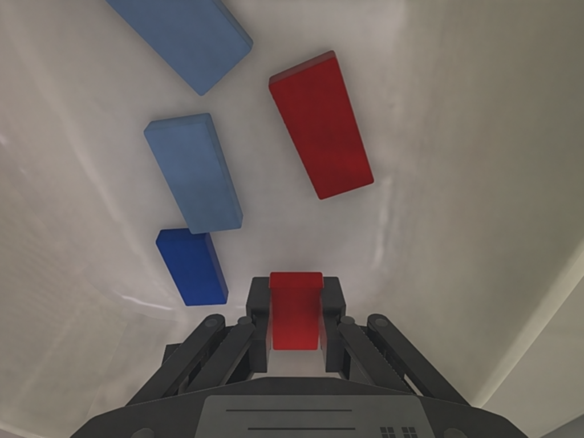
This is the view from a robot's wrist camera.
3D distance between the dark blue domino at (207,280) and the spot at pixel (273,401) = 8.0cm.
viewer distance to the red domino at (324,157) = 10.5cm.
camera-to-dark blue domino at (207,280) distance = 14.4cm.
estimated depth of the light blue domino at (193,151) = 10.3cm.
